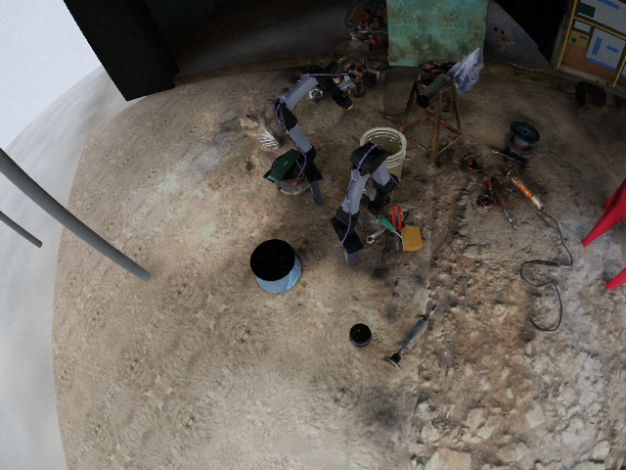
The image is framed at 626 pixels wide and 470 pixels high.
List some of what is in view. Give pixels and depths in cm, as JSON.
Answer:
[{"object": "rusty cylinder", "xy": [533, 193], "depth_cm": 146.8}, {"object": "short black-topped blue cylinder", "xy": [279, 271], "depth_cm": 148.7}, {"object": "grey spool", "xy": [516, 145], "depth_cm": 174.6}, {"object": "rusty brown metal stand", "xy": [438, 101], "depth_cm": 148.3}, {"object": "crumpled blue-grey sheet", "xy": [465, 77], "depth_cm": 202.8}]

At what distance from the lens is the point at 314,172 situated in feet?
5.001

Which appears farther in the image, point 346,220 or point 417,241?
point 417,241

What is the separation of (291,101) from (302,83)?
0.296ft

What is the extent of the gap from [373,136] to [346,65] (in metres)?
1.186

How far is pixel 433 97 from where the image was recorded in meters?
1.525

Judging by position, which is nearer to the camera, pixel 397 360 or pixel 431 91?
pixel 397 360

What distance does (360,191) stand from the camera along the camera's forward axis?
3.697 feet

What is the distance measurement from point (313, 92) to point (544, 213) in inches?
78.37

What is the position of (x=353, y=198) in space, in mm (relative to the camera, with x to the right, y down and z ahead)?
(158, -143, 1134)

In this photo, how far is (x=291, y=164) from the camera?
5.881 feet

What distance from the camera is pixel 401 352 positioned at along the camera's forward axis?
1.250 m

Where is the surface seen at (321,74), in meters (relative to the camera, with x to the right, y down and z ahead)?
(0.035, -0.665, 1.101)

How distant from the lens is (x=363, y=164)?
3.378 ft

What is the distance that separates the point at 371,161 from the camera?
1013 mm

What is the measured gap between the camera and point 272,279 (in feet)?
4.757

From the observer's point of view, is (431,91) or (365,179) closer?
(365,179)

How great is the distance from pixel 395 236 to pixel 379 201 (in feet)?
0.943
